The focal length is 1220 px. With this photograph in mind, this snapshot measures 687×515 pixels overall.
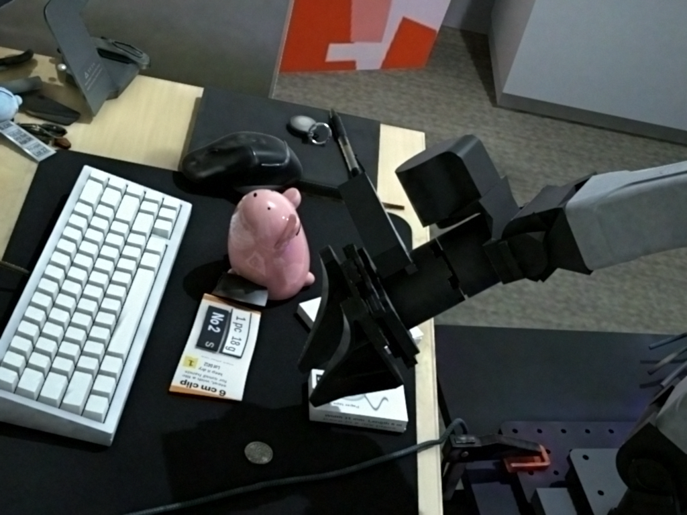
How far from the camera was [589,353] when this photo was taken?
4.231 ft

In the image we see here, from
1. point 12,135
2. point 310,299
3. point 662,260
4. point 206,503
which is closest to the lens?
point 206,503

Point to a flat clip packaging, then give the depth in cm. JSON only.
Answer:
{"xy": [215, 353], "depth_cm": 110.9}

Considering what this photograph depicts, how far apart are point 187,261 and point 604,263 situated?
1.530 feet

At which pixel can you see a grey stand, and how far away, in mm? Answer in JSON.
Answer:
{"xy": [80, 59], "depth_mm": 1333}

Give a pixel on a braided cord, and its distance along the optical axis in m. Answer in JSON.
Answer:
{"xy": [440, 440], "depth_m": 1.099}

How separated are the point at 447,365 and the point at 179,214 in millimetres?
310

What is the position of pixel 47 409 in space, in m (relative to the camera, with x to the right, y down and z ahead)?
(-0.241, 0.123, 0.989)

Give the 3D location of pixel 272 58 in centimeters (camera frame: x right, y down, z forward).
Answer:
(-9.2, -25.7, 157.1)

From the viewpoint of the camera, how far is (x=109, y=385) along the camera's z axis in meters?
1.023

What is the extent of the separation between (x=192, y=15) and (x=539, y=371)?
642mm

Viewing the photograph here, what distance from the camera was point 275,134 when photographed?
4.539 ft

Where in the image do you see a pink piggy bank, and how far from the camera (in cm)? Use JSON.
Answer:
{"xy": [270, 242], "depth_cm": 113.9}

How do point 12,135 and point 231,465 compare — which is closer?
point 231,465

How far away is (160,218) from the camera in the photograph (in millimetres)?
1206

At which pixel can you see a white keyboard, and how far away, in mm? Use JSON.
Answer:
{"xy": [77, 355], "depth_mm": 1041}

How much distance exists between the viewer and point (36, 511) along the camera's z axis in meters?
0.945

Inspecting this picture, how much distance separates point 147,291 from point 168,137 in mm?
291

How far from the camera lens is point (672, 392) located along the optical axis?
96.6 cm

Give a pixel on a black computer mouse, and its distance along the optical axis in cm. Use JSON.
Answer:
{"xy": [268, 167], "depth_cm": 128.8}

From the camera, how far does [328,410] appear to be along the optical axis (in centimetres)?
107.3

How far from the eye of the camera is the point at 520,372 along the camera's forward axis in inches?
48.91

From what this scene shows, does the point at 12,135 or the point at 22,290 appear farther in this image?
the point at 12,135
